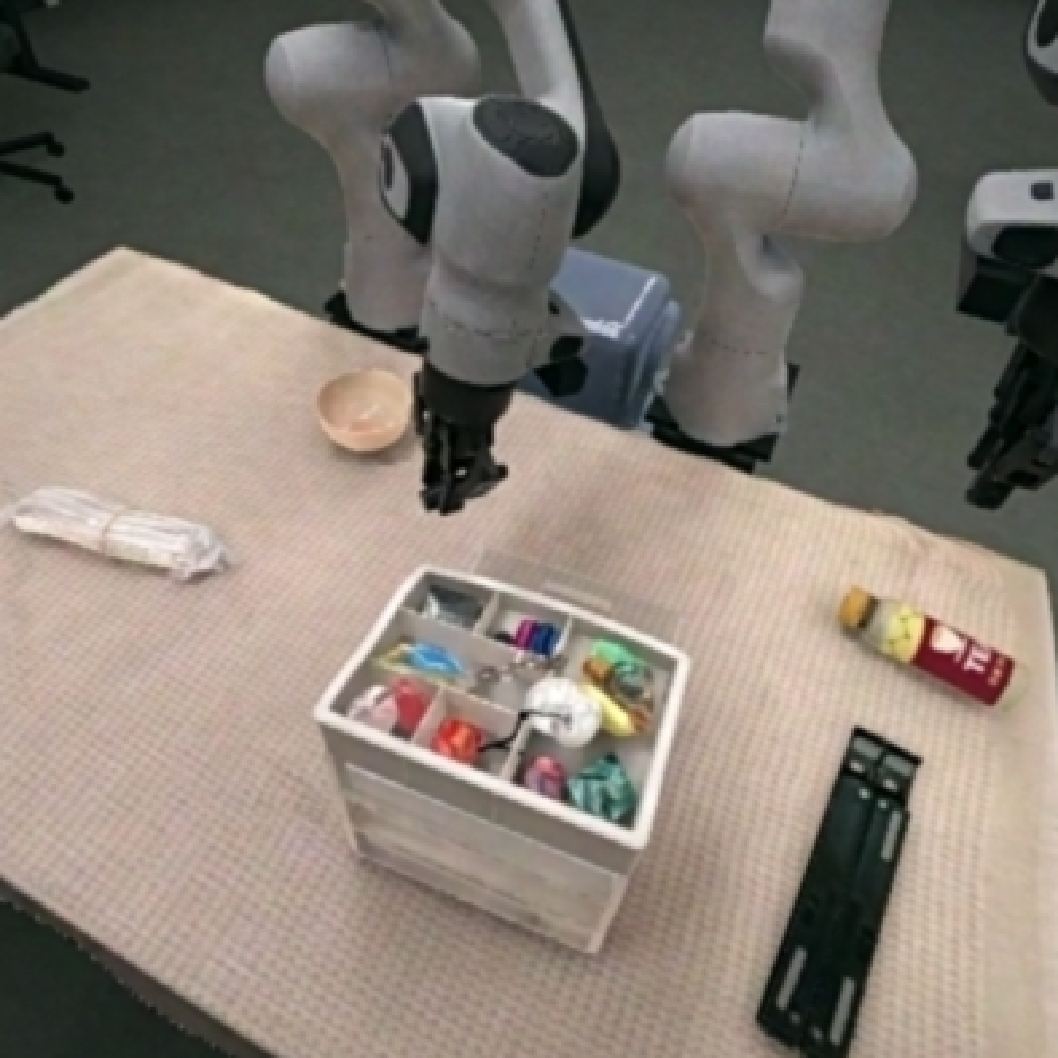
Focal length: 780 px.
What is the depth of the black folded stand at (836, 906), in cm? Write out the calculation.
Real size ≈ 26.9 cm
Edges: (798, 1049), (883, 737)
Size in the image = √((883 - 798)² + (1049 - 737)²) = 323 px
Distance = focal length × real size / size in the image = 780 × 26.9 / 323 = 65.0 cm
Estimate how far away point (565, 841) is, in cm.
46.9
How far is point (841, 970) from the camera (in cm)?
59.8
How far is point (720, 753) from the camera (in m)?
0.727
